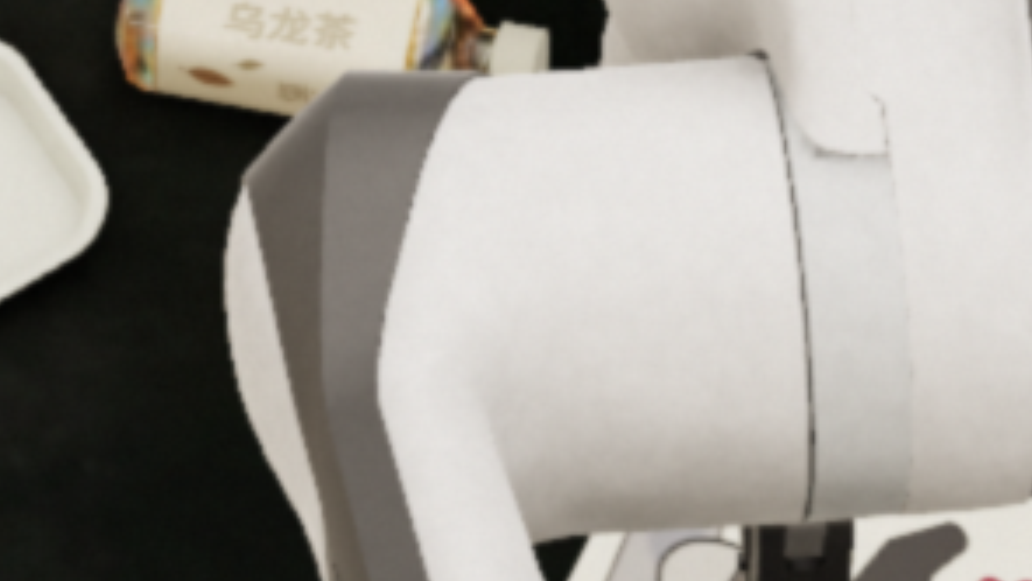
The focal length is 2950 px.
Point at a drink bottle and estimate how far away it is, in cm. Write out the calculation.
Pixel: (281, 50)
Endpoints: (119, 9), (489, 62)
Apparent size = √((489 − 119)² + (62 − 9)²) = 374 px
True size ≈ 16.3 cm
Distance from the camera = focal length × true size ÷ apparent size = 2950 × 16.3 ÷ 374 = 128.6 cm
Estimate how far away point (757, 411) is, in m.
0.57
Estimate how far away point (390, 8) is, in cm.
126.8
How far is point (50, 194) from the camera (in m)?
1.31
